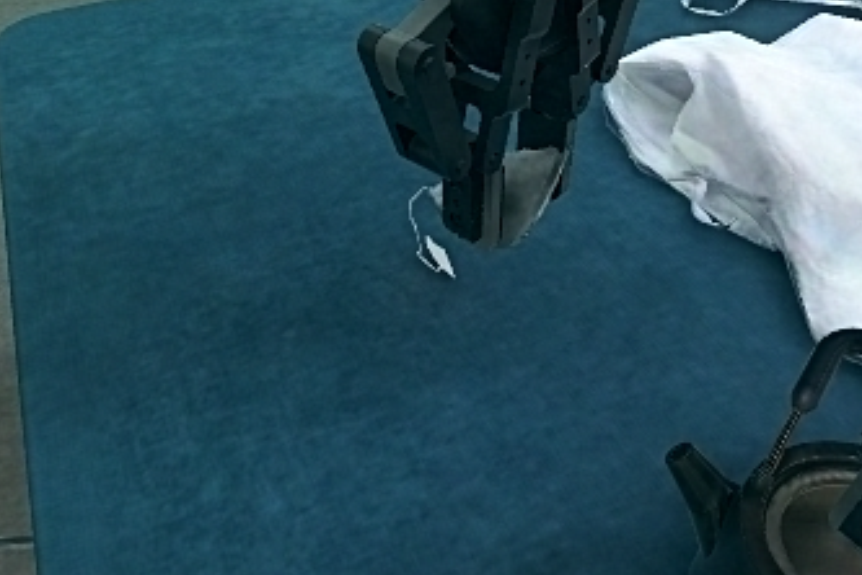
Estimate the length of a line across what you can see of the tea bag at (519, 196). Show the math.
Actual size ≈ 4.1 cm
Edge pixels: (499, 248), (538, 150)
Size in pixels = √((538 − 499)² + (248 − 150)²) = 105 px
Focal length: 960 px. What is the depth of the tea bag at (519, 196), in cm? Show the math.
Depth = focal length × actual size / size in pixels = 960 × 4.1 / 105 = 37.5 cm
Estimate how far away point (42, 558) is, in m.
0.377
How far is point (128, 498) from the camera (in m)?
0.398
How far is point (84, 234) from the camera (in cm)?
54.5
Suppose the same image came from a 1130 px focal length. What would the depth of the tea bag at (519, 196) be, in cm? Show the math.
Depth = focal length × actual size / size in pixels = 1130 × 4.1 / 105 = 44.1 cm
